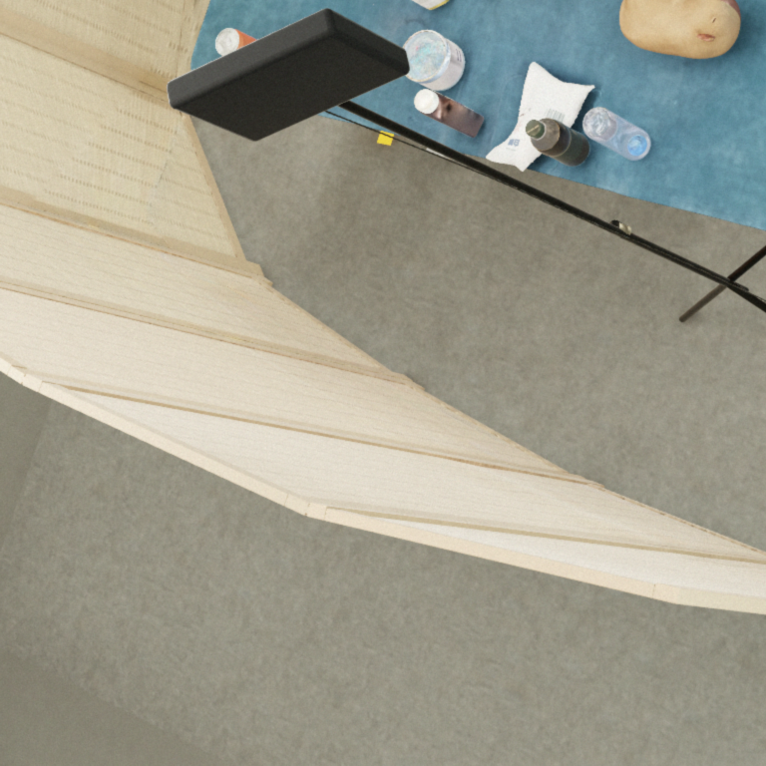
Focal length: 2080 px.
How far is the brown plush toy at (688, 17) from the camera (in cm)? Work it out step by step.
Actual span: about 20.8 cm
Opposite edges: (621, 4), (739, 27)
Span in the image = sqrt((739 - 621)^2 + (27 - 4)^2) = 120 px
Distance from the camera = focal length * actual span / span in the image = 2080 * 20.8 / 120 = 360.5 cm
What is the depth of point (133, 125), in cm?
473.8
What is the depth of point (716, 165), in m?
3.519
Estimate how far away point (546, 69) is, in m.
3.718
